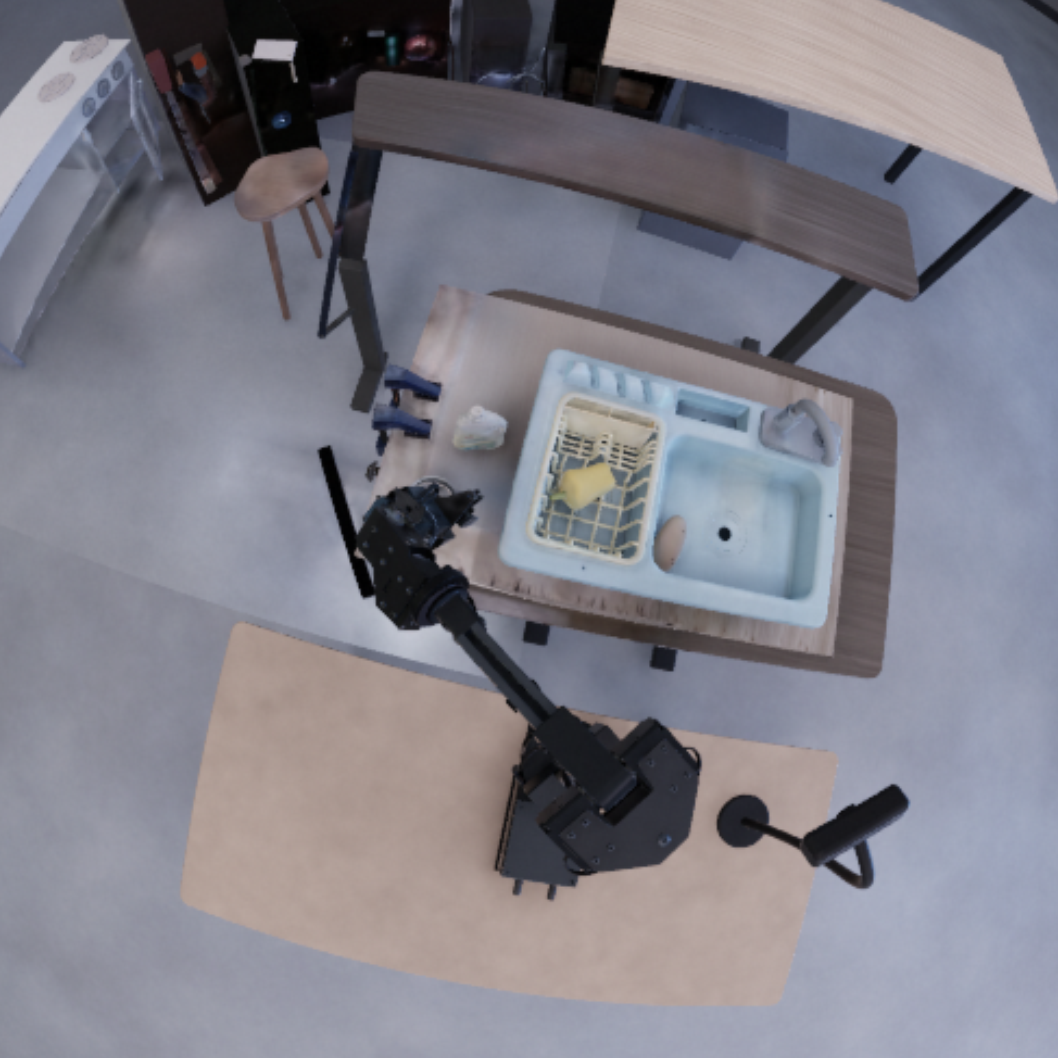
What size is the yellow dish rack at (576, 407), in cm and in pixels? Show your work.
True size ~ 18.1 cm
Edges: (581, 553), (619, 403)
Apparent size = sqrt((619 - 581)**2 + (553 - 403)**2) = 155 px
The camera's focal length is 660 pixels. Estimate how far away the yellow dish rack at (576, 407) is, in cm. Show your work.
Distance from the camera = focal length * true size / apparent size = 660 * 18.1 / 155 = 77.1 cm
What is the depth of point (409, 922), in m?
0.647
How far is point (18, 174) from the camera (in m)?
1.086
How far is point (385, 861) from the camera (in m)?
0.664
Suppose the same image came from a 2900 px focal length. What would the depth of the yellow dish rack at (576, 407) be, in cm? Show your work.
Distance from the camera = focal length * true size / apparent size = 2900 * 18.1 / 155 = 338.6 cm
